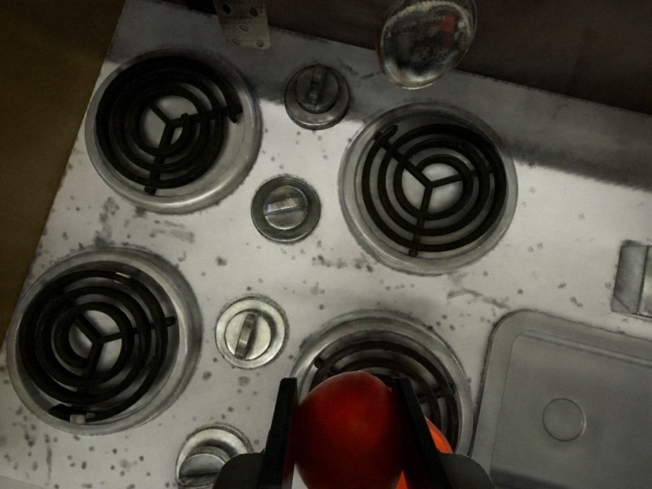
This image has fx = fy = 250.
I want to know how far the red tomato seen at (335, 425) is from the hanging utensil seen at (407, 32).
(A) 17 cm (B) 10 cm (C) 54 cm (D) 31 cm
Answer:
A
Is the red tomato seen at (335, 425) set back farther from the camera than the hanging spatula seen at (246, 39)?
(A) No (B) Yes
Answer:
A
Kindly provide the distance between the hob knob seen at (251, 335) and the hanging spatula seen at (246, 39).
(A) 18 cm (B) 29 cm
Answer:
A
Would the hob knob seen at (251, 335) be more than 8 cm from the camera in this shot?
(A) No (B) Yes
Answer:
B
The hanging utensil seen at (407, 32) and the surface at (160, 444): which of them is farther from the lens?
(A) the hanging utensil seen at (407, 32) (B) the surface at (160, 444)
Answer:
B
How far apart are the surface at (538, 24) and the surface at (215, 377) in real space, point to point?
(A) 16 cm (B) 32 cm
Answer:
B
